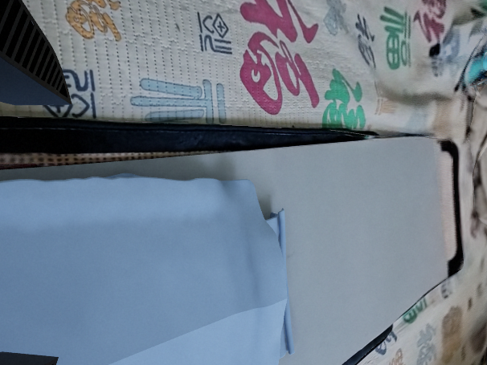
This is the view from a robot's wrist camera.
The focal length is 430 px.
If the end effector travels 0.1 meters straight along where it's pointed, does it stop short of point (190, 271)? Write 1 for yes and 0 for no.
1
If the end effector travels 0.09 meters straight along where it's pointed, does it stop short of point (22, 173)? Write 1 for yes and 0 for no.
1
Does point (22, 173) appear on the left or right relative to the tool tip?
left
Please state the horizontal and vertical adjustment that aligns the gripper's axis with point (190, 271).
left by 0.019 meters / down by 0.043 meters
